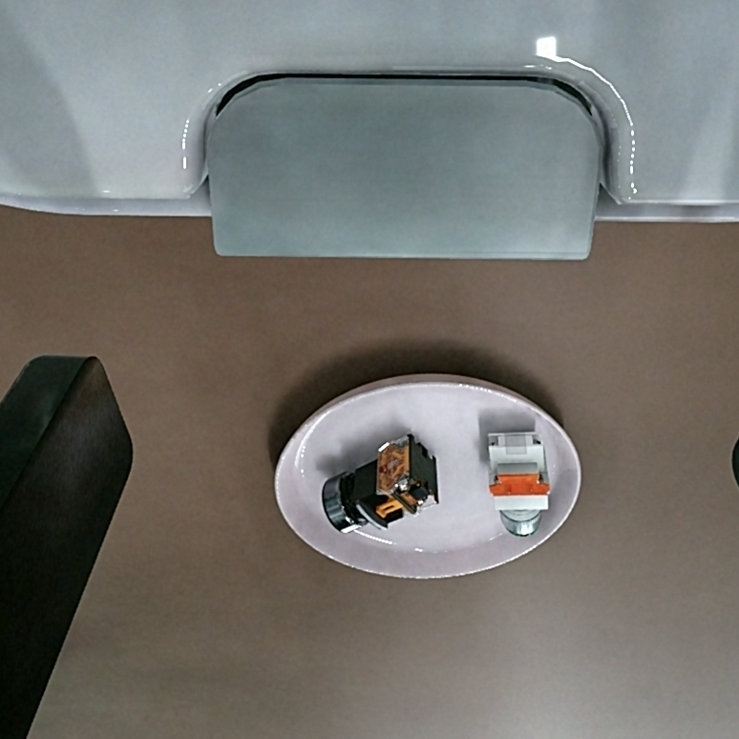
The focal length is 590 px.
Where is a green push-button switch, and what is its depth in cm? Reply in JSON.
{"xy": [517, 458], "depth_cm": 33.6}
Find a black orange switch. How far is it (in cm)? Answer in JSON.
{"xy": [405, 488], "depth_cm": 33.3}
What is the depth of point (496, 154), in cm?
9.1
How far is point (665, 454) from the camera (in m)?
0.37
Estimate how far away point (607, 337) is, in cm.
31.7
